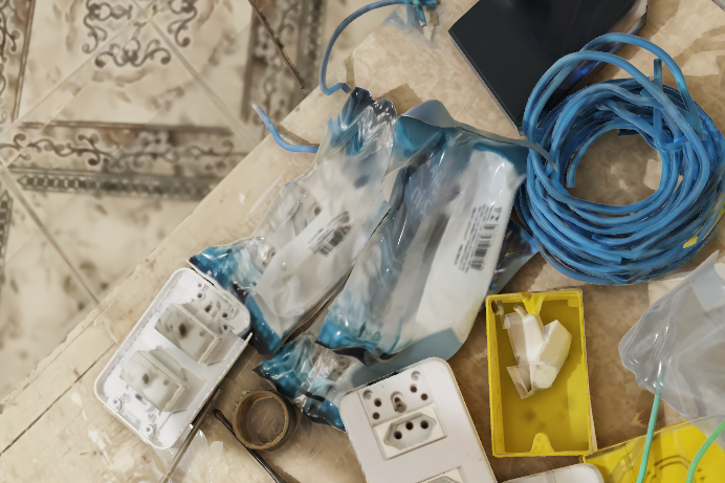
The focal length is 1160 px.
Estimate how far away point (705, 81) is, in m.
0.811
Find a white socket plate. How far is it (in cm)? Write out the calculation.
Location: (148, 387)
Edges: (125, 425), (221, 293)
Size in pixels = √((221 − 125)² + (425 − 293)²) = 163 px
Actual size ≈ 12.1 cm
Depth = focal length × actual size ÷ size in pixels = 1160 × 12.1 ÷ 163 = 86.1 cm
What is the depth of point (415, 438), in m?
0.775
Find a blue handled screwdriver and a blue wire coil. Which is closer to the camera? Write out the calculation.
Blue handled screwdriver: at (175, 460), depth ≈ 84.6 cm
Blue wire coil: at (658, 112), depth ≈ 75.3 cm
Depths: 75.3 < 84.6
Closer: blue wire coil
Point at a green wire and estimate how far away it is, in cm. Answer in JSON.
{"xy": [657, 403], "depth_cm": 75.1}
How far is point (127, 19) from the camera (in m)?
1.778
